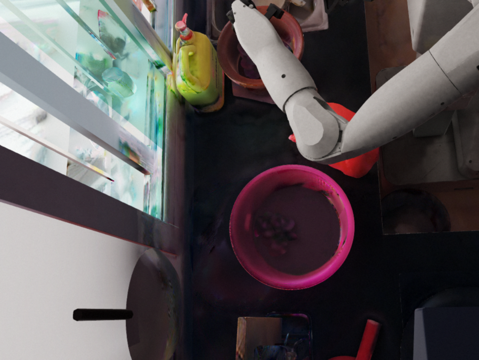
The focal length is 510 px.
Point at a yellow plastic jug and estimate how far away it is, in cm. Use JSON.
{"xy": [208, 76], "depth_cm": 147.2}
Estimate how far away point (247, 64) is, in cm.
157.7
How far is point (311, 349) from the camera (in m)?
1.381
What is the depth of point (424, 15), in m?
1.124
